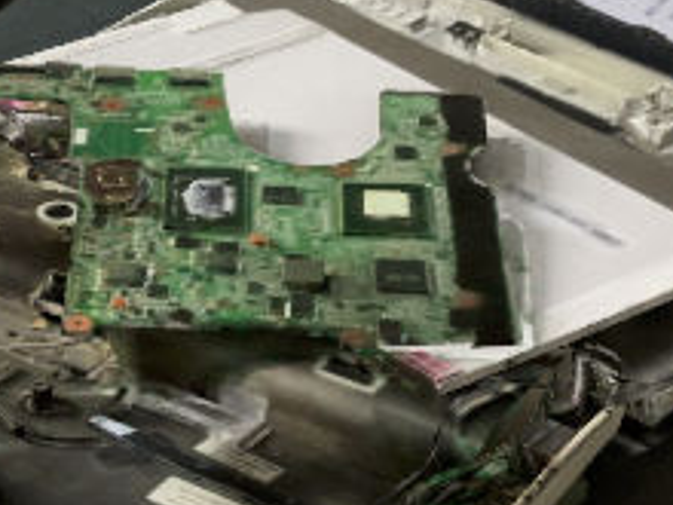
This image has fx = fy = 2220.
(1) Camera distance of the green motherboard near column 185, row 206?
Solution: 66 cm.
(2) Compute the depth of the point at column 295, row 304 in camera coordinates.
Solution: 63 cm.
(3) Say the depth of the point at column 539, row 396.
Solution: 62 cm.
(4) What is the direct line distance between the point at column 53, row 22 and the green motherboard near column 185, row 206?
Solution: 24 cm.
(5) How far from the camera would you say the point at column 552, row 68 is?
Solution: 79 cm.
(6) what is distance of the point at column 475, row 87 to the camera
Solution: 76 cm.
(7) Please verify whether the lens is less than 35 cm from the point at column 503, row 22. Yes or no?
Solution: No.
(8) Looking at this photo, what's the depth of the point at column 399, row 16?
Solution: 82 cm.
